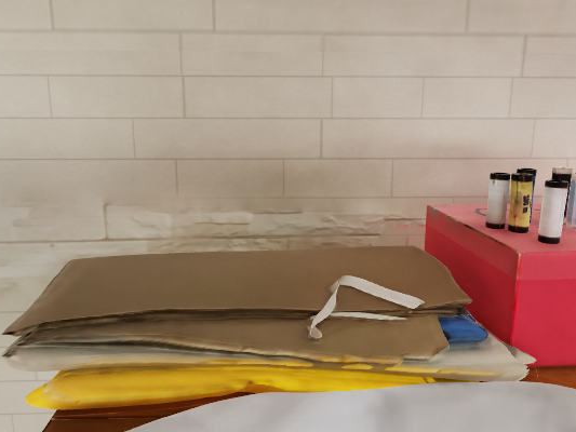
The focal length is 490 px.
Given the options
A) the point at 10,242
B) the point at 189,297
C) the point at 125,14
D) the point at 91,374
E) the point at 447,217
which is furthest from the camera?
the point at 10,242

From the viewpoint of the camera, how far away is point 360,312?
1.338 ft

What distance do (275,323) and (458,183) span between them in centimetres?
42.6

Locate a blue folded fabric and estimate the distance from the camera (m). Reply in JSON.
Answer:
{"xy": [456, 325], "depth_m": 0.408}

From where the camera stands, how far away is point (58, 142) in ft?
2.186

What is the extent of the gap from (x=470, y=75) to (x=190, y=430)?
0.639 meters

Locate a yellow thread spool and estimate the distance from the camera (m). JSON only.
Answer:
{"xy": [522, 199], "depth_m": 0.472}

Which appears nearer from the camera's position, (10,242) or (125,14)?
(125,14)

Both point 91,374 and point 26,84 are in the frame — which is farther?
point 26,84

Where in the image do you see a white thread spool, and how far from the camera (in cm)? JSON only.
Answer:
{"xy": [558, 202], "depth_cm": 43.1}

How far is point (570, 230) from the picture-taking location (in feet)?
1.608

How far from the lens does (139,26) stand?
25.24 inches

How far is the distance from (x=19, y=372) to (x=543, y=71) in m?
0.877

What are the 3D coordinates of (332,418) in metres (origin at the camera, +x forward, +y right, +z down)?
(0.165, 0.015, 0.068)

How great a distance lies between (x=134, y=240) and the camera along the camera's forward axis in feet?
2.301

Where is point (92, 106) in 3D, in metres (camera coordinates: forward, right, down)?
(0.659, -0.265, -0.149)

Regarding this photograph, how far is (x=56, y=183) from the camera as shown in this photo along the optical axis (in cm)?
67.8

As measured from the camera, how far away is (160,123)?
669 mm

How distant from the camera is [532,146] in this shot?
70.5 centimetres

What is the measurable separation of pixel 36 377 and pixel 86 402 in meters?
0.468

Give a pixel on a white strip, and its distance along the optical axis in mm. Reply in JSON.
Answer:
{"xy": [320, 316], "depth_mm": 392}
